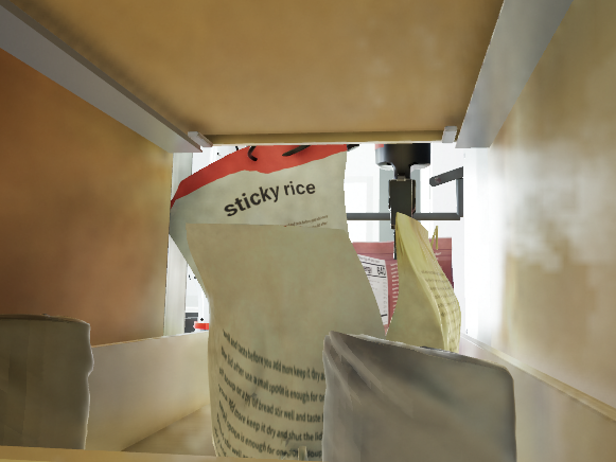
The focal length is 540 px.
[request] State how much farther from the camera the point at x=60, y=2 is than the point at x=392, y=448. (Unit: cm) Reply in plain English.
[reply] From the viewpoint, the point at x=60, y=2 is farther than the point at x=392, y=448 by approximately 6.2 cm.
[request] Roughly how far is the point at x=171, y=42 from the point at x=438, y=156 in the actual scene? (Unit: cm) Reply in plain English.
[reply] The Euclidean distance from the point at x=171, y=42 to the point at x=438, y=156 measures 227.5 cm.
[request] what depth is the point at x=171, y=42 at
(Unit: cm) Reply in plain English.
[reply] The distance between the lens and the point at x=171, y=42 is 38.4 cm.
[request] What's the distance from my viewpoint to the point at x=204, y=431? (Unit: cm) Reply in plain English.
[reply] The distance from the camera to the point at x=204, y=431 is 53.7 cm.
[request] what is the distance from camera to the point at x=438, y=156 minus the distance to the point at x=228, y=319
(Unit: cm) Reply in plain English.
[reply] The difference in camera distance, the point at x=438, y=156 minus the point at x=228, y=319, is 211.8 cm.
[request] depth of the point at x=287, y=349
(Unit: cm) Reply in plain English.
[reply] The distance from the camera to the point at x=287, y=349 is 39.2 cm.
[request] Estimate the true distance between the point at x=287, y=349 and the point at x=204, y=431. (Unit: cm) Reply in plain English.
[reply] The actual distance between the point at x=287, y=349 and the point at x=204, y=431 is close to 20.2 cm.
